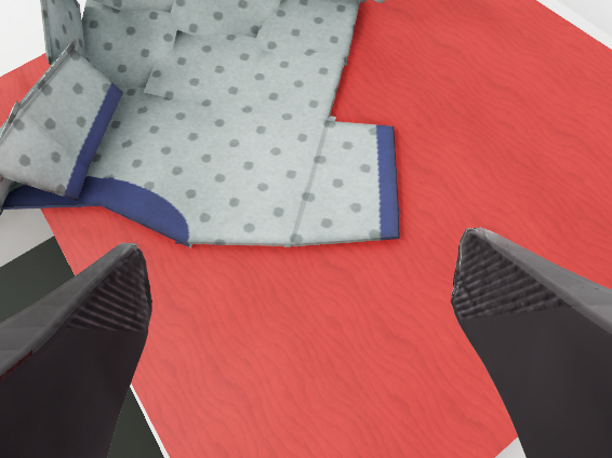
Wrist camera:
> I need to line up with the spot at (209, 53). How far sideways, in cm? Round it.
7 cm left.
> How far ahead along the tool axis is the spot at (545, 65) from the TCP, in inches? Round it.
13 in.
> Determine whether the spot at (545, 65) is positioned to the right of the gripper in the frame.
Yes.
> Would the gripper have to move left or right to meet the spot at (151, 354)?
Left.
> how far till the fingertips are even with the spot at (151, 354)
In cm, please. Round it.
15 cm.
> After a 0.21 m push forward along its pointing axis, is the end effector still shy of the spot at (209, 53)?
Yes.
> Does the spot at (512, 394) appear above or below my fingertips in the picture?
Below.
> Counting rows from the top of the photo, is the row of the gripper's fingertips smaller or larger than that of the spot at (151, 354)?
Smaller.
